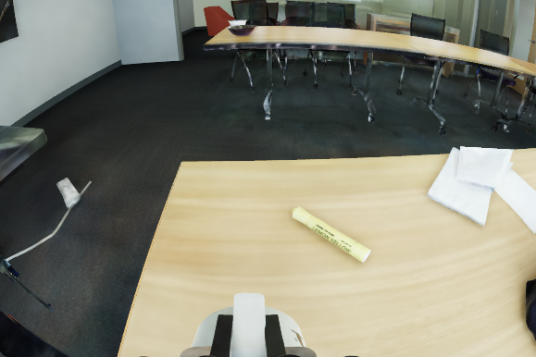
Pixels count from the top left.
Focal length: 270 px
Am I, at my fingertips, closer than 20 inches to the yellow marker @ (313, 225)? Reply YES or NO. YES
